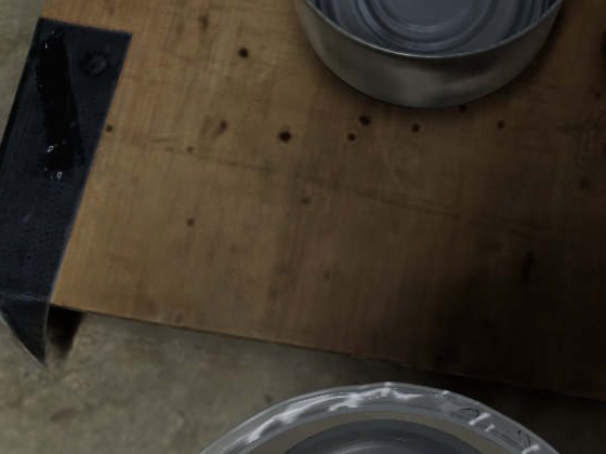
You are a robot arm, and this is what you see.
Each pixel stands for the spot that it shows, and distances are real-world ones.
Prompt: How far apart, point to point, are the spot at pixel (466, 72) and the spot at pixel (265, 24)? Tell me briefly.
Response: 0.071 metres or so.

Prompt: How far apart, point to point, are the spot at pixel (13, 15) and the spot at pixel (521, 184)? Tell me briefly.
Response: 0.186 metres or so.

Prompt: How far apart, point to point, are the spot at pixel (144, 150) and the spot at pixel (486, 119)? Tell me briefly.
Response: 0.106 metres or so.

Prompt: Depth reading at the spot at pixel (466, 72)? Tell me briefly.
Response: 0.183 metres.

Prompt: What's the range from the camera to the spot at pixel (521, 184)? Tell me briefly.
Response: Approximately 0.195 metres.

